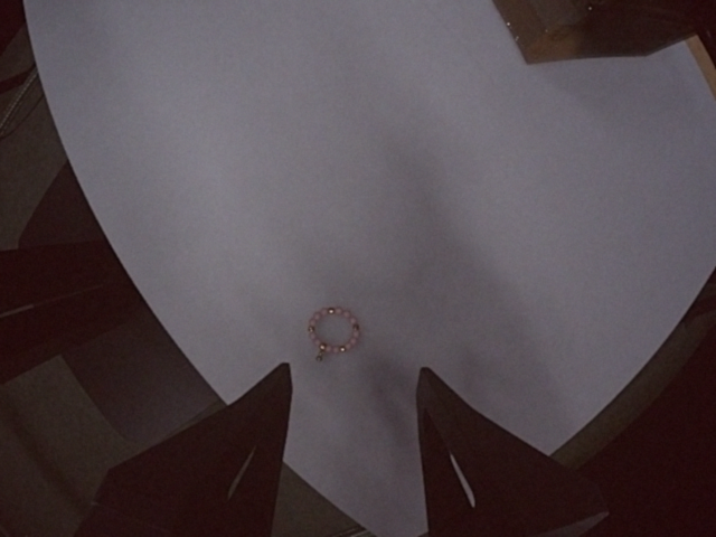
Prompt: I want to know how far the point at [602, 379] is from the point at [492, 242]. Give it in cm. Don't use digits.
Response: Fourteen centimetres

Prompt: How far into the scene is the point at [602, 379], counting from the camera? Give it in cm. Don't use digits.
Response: Eighteen centimetres

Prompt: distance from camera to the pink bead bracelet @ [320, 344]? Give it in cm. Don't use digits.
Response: Seventeen centimetres

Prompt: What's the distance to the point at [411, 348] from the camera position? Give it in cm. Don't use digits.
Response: Seventeen centimetres

